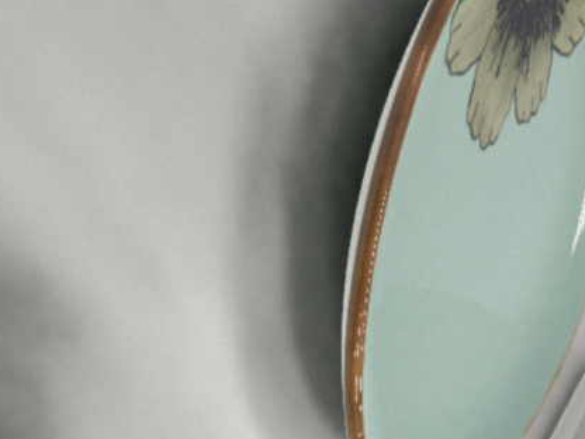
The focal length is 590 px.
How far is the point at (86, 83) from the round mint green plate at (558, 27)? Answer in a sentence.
The round mint green plate at (558, 27) lies at a distance from the point at (86, 83) of about 16.3cm.
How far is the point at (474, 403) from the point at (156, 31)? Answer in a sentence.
The point at (156, 31) lies at a distance from the point at (474, 403) of about 17.8cm.
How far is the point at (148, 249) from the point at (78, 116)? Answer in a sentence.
The point at (78, 116) lies at a distance from the point at (148, 249) of about 2.4cm.
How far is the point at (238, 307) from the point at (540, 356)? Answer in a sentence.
The point at (540, 356) lies at a distance from the point at (238, 307) of about 17.6cm.
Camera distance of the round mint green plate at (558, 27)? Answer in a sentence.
The depth of the round mint green plate at (558, 27) is 19.4cm.
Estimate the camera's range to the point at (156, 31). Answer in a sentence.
As far as I can tell, the point at (156, 31) is 9.4cm from the camera.
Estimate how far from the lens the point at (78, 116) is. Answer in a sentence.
In this image, the depth of the point at (78, 116) is roughly 8.7cm.
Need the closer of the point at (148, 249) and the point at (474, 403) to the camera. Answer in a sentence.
Of the point at (148, 249) and the point at (474, 403), the camera is closer to the point at (148, 249).
